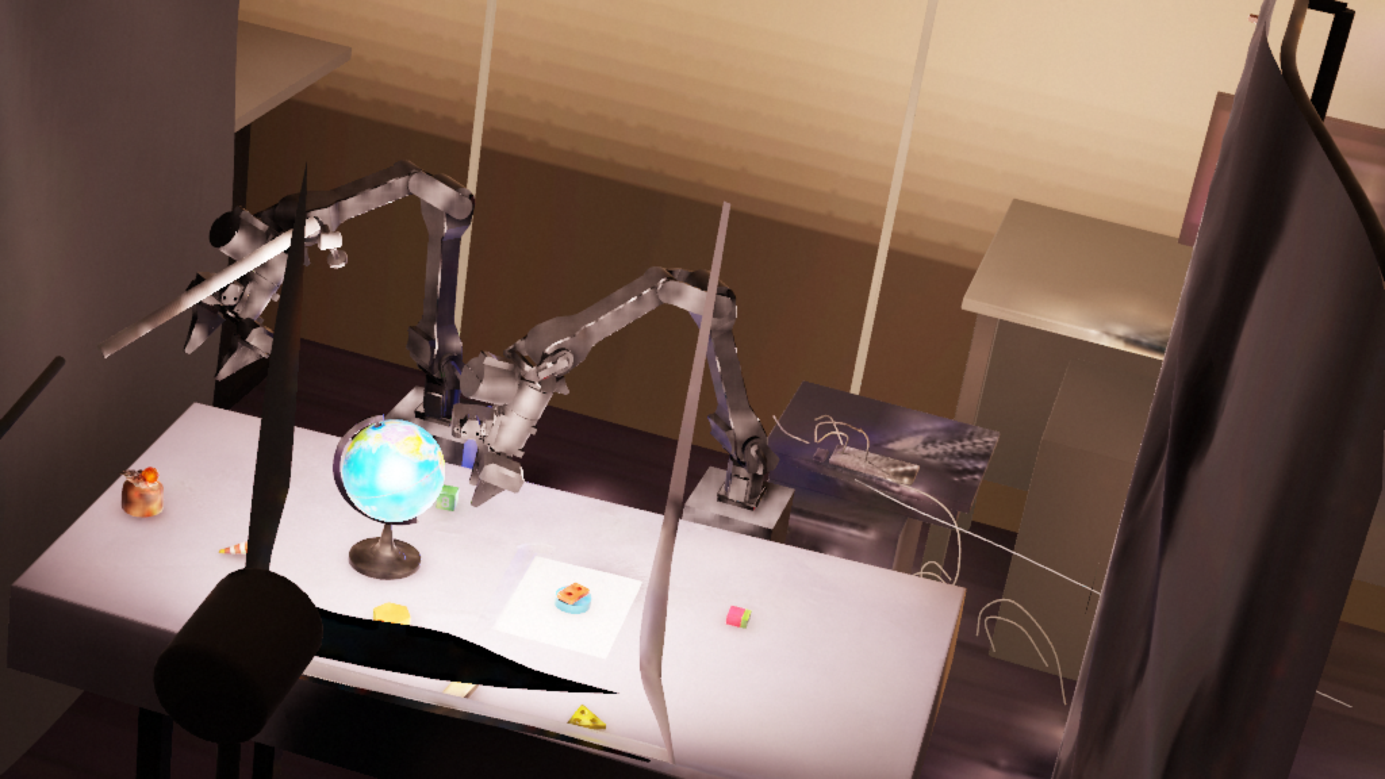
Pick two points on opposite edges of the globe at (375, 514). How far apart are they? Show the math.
Real span ≈ 22.6 cm
Edges: (359, 573), (402, 420)
Span in pixels = √((402 - 359)² + (573 - 420)²) = 159 px
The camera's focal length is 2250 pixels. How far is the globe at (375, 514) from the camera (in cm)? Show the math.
Distance = focal length · real span / span in pixels = 2250 · 22.6 / 159 = 319.8 cm
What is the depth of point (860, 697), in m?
3.023
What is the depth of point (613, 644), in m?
3.049
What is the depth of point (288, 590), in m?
2.263
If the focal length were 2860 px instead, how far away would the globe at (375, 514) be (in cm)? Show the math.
Distance = focal length · real span / span in pixels = 2860 · 22.6 / 159 = 406.5 cm
